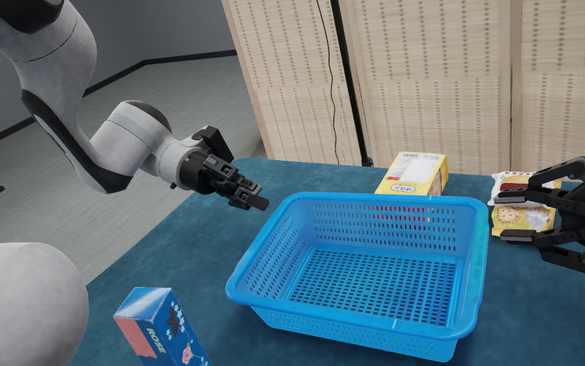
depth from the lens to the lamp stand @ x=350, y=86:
4.2 ft
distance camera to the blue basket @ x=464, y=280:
2.1 ft
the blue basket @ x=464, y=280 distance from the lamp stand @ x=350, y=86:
2.6 ft
